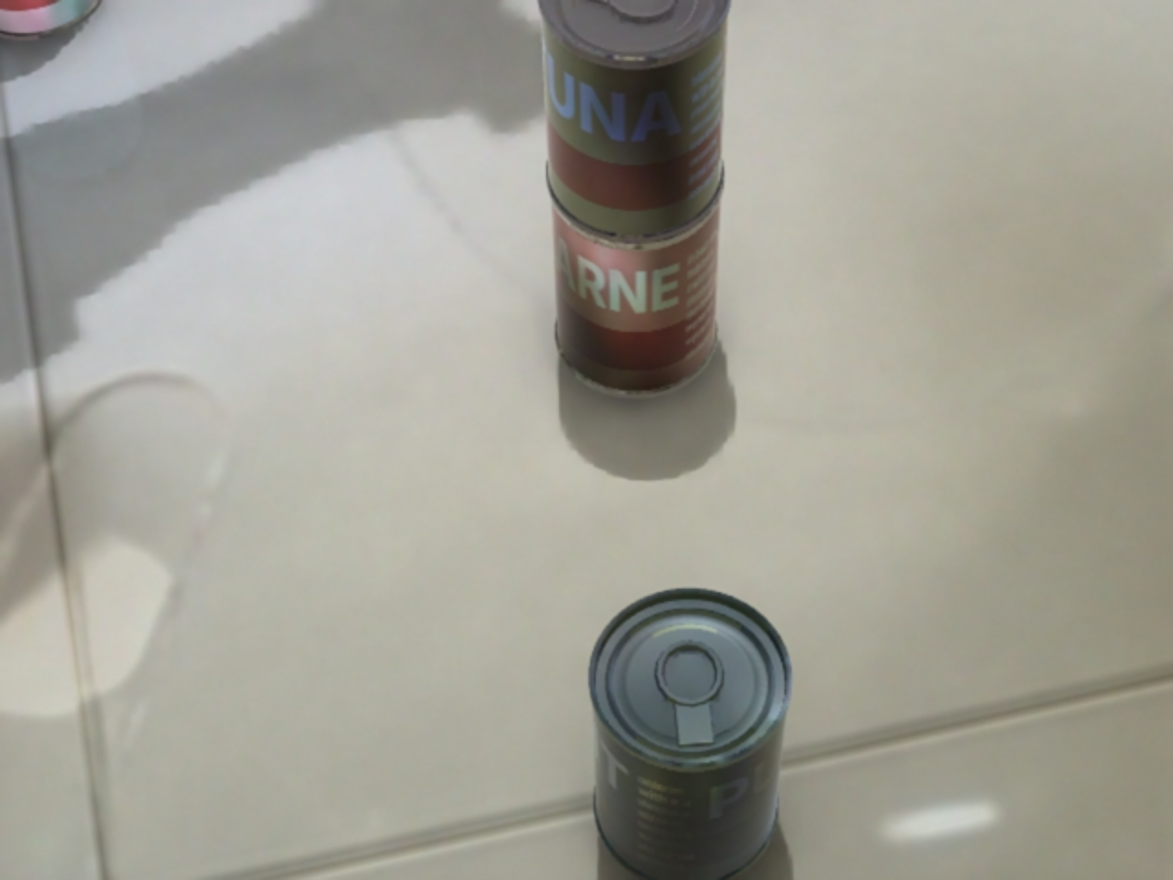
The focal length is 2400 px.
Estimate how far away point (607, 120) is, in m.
0.670
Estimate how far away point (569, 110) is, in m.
0.677
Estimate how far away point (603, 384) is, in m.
0.776
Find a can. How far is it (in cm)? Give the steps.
Location: (704, 778)
Edge pixels: (593, 734), (783, 734)
Size in the image = 783 - 593 = 190 px
Real size ≈ 5.0 cm
Distance from the camera = focal length × real size / size in the image = 2400 × 5.0 / 190 = 63.2 cm
